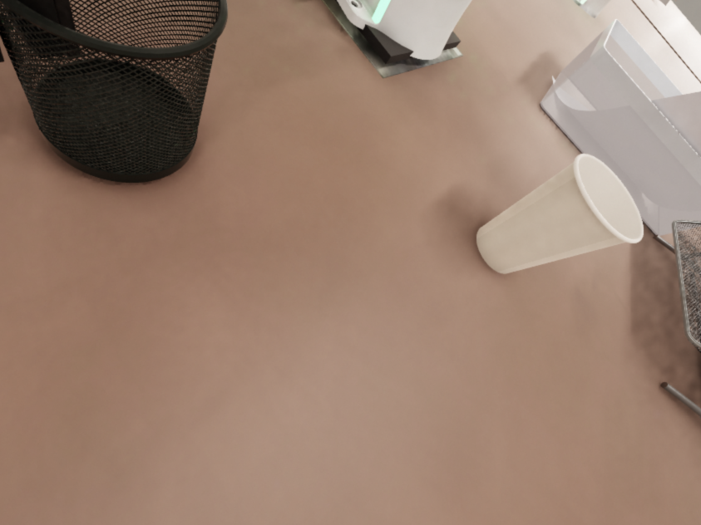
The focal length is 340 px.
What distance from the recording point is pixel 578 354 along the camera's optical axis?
1.170 ft

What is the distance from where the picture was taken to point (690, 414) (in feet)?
1.388

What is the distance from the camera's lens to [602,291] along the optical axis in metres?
0.431

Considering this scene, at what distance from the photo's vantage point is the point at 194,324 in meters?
0.184

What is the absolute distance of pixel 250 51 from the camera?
0.930 ft

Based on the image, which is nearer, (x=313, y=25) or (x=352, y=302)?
(x=352, y=302)

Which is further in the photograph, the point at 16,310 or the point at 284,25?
the point at 284,25

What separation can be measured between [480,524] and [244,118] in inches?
13.03

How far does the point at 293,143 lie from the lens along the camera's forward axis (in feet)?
0.886

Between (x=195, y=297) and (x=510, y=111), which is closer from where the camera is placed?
(x=195, y=297)

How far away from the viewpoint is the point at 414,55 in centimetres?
38.6

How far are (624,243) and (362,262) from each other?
47.0cm

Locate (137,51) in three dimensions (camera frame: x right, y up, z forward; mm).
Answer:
(-78, 77, 116)

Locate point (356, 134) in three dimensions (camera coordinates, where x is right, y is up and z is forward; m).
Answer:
(0.004, 0.120, 0.312)

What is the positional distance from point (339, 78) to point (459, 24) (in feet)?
1.094

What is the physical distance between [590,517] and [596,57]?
0.550m

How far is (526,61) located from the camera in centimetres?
61.8

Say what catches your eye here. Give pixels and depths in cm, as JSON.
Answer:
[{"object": "black mesh pen holder", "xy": [102, 98], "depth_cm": 13.2}]
